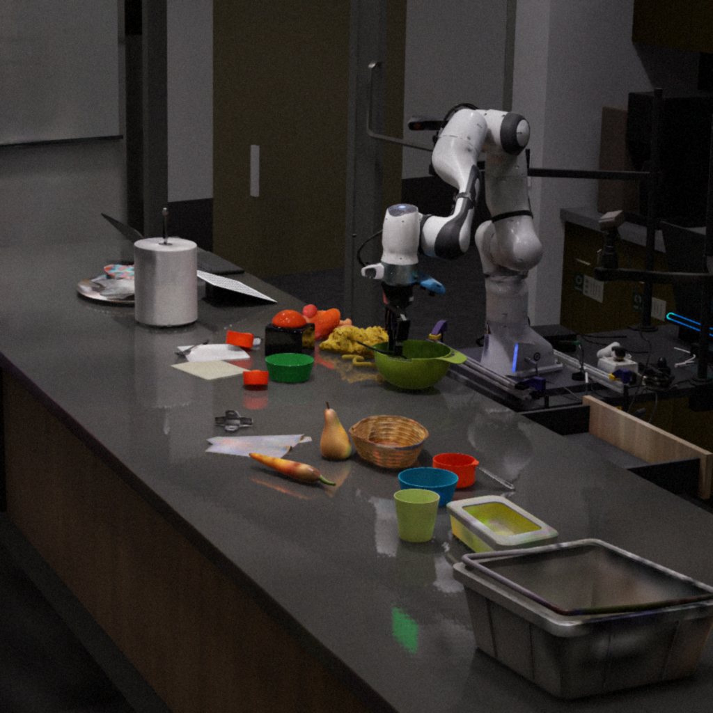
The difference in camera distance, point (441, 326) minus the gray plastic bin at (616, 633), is two hundred thirty-three centimetres.
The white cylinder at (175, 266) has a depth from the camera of four hundred eighty centimetres.
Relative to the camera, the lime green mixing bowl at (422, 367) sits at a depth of four hundred twenty-five centimetres.
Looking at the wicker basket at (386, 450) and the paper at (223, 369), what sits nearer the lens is the wicker basket.
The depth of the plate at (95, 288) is five hundred twenty-nine centimetres.
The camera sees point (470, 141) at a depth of four hundred thirty-eight centimetres.
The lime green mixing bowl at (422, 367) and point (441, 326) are seventy-six centimetres apart.
